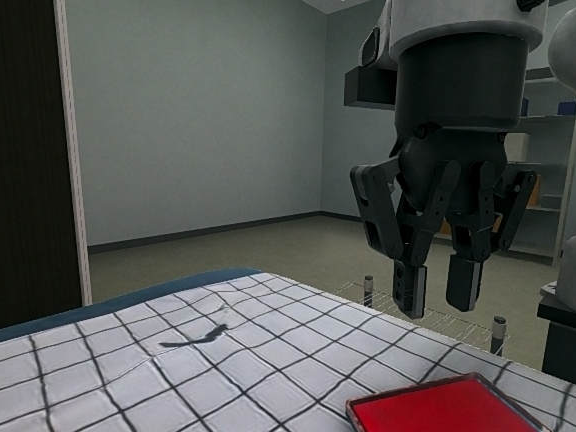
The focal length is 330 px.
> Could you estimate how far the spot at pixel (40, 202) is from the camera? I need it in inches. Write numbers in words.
Thirty inches
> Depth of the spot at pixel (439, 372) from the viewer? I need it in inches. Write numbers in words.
Eleven inches
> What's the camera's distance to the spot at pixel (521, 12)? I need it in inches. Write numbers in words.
Six inches
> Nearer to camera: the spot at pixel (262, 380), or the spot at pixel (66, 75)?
The spot at pixel (262, 380)
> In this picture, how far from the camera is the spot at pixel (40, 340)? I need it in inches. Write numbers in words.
Fourteen inches
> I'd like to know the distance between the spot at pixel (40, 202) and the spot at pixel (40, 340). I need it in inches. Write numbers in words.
Twenty-one inches
